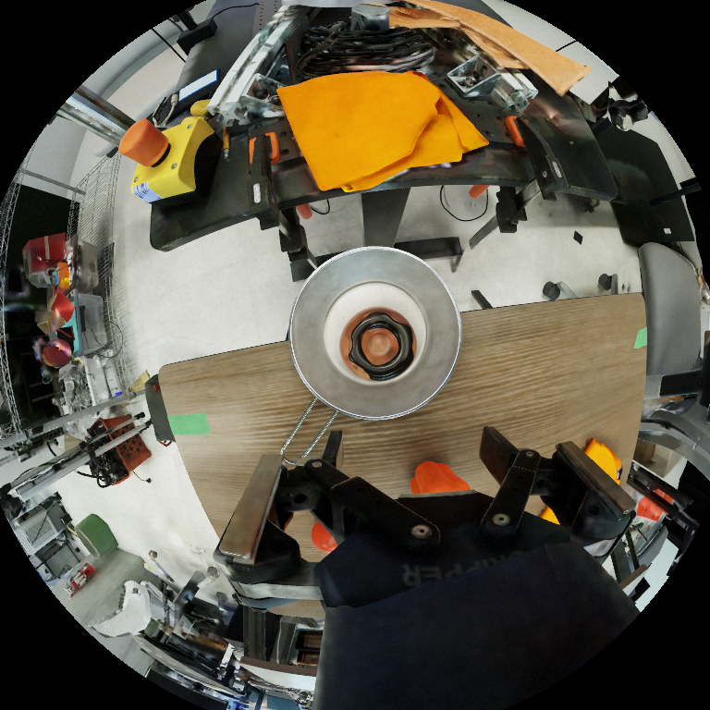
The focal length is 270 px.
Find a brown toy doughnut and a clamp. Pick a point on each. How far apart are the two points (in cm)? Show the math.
Brown toy doughnut: at (369, 357), depth: about 19.9 cm
Clamp: at (545, 181), depth: about 16.2 cm
Difference in the image plane: about 23.0 cm
Depth difference = 19.9 - 16.2 = 3.7 cm
Total distance = sqrt(difference in the image plane^2 + depth difference^2) = sqrt(23.0^2 + 3.7^2) = 23.3 cm
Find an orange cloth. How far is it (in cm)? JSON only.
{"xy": [378, 108], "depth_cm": 16.7}
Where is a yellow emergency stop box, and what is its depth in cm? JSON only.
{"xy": [193, 154], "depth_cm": 16.6}
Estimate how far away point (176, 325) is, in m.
0.963
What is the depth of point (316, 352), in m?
0.220
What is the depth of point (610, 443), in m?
0.226
